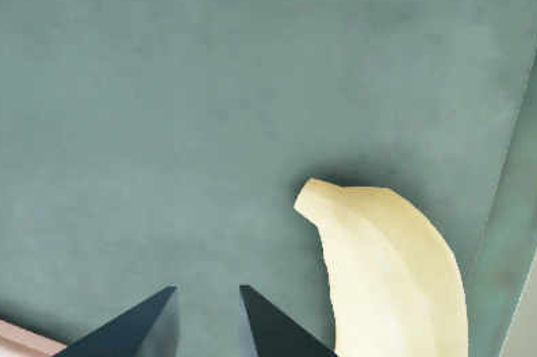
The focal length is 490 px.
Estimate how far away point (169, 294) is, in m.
0.076
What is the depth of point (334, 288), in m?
0.139
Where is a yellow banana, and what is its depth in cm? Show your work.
Position in the image: (369, 241)
Endpoints: (334, 313), (461, 278)
Size in pixels = sqrt((461 - 334)^2 + (313 - 278)^2) = 132 px
Physical size: about 3.5 cm
Distance = focal length * physical size / size in pixels = 490 * 3.5 / 132 = 13.0 cm
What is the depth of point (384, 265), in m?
0.126
